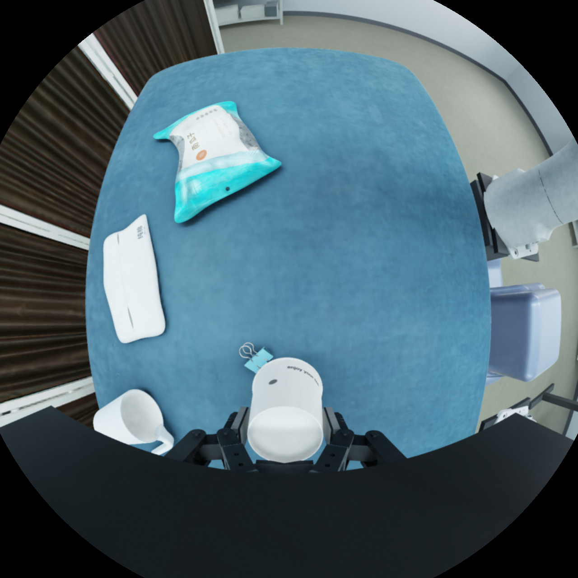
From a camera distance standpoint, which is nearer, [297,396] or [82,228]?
[297,396]

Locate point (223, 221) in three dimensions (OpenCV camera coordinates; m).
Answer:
(-0.090, -0.091, 0.286)

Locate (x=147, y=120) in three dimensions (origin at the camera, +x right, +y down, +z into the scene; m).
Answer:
(-0.294, -0.350, 0.302)

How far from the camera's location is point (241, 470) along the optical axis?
0.259 feet

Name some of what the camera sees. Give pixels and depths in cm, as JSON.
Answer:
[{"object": "blue binder clip", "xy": [255, 360], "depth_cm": 26.1}, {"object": "white paper cup", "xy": [282, 396], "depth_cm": 14.4}]

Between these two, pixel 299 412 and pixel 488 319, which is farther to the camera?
pixel 488 319

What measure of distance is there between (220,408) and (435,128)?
64.2 cm

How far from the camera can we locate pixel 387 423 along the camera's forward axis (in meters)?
0.267

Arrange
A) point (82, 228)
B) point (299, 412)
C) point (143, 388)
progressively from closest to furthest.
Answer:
point (299, 412)
point (143, 388)
point (82, 228)

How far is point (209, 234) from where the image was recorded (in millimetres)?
284

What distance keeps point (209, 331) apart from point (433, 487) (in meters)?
0.289

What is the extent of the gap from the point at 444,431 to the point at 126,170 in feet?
2.419

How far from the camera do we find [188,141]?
0.264 m

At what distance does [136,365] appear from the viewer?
27.1 cm

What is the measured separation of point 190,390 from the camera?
0.269m

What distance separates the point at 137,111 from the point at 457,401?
0.865 meters

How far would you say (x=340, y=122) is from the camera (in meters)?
0.300

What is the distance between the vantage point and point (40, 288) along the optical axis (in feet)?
1.288
